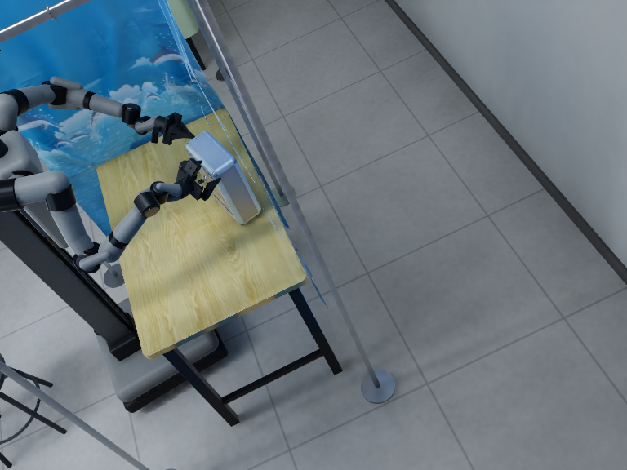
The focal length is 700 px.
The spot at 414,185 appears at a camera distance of 3.36 m.
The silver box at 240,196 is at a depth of 2.40 m.
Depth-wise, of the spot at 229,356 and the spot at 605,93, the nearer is the spot at 605,93.
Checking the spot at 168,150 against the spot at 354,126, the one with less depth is the spot at 168,150.
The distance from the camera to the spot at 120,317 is 2.84 m.
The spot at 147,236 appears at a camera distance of 2.59 m.
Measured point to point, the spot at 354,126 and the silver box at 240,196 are 1.46 m apart.
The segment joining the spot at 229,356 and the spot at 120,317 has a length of 0.51 m.
